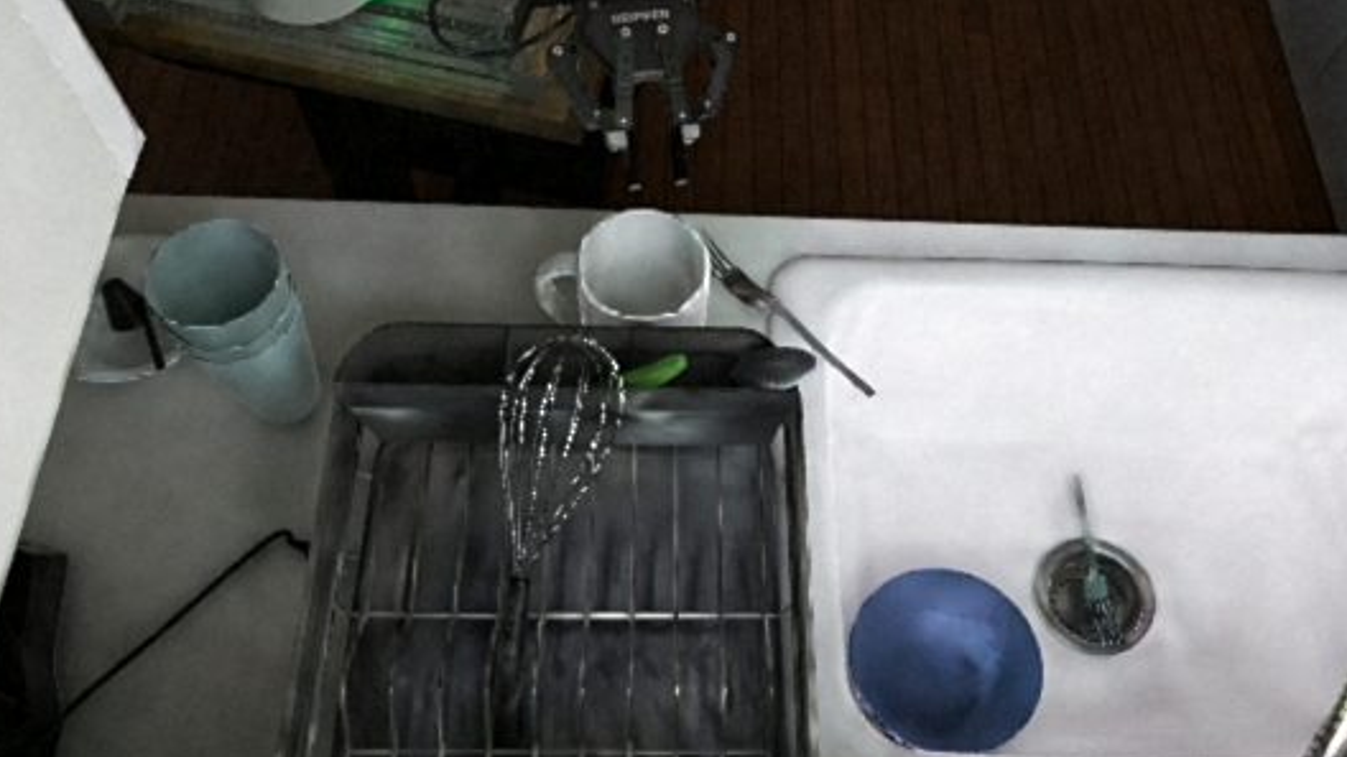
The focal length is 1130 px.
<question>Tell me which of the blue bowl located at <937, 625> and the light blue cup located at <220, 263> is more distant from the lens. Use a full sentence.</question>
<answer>Between the blue bowl located at <937, 625> and the light blue cup located at <220, 263>, the greater distance from the camera belongs to the blue bowl.</answer>
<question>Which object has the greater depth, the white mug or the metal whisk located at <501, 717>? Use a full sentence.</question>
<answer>Comparing the white mug with the metal whisk located at <501, 717>, the object at greater depth is the white mug.</answer>
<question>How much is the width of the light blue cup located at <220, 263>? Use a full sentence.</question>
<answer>Edge to edge, the light blue cup located at <220, 263> spans 9.1 cm.</answer>
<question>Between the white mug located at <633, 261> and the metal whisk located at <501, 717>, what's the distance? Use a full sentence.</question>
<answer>The white mug located at <633, 261> and the metal whisk located at <501, 717> are 34.9 cm apart.</answer>
